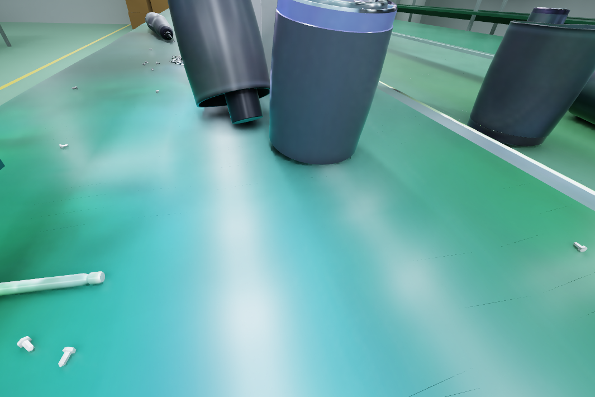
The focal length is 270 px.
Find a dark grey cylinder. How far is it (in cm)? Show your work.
Position in the image: (232, 39)
Opposite edges: (179, 52), (259, 32)
Apparent size = √((259 - 179)² + (52 - 32)²) = 82 px
Actual size ≈ 6.7 cm
Distance from the camera = focal length · actual size / apparent size = 270 · 6.7 / 82 = 22.1 cm
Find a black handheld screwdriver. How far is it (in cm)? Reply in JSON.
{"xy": [151, 20], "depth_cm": 66.3}
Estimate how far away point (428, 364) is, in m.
0.089
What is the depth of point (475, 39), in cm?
86.3
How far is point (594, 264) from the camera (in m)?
0.126
